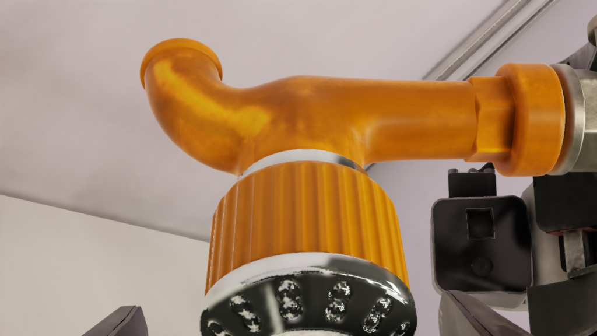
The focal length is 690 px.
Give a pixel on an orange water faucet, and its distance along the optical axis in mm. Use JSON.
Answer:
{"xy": [318, 250], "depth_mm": 113}

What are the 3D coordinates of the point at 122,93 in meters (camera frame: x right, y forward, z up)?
(-0.148, 0.583, 0.063)

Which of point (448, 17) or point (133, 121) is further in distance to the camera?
point (448, 17)

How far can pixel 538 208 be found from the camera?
0.906ft

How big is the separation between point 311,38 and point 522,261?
406 mm

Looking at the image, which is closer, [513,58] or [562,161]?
[562,161]

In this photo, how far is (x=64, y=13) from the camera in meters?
0.495

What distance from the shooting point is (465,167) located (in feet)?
2.594

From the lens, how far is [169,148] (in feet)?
2.202

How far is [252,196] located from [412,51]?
66.6 cm

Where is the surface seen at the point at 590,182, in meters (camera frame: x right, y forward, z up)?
(0.109, 0.258, -0.006)

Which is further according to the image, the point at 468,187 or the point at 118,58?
the point at 118,58

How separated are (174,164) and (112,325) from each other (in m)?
0.573

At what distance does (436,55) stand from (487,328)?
0.710 metres

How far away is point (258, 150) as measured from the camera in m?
0.142

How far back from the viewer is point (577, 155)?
0.154 metres

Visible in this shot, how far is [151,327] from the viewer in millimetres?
582

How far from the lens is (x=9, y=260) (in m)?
0.510
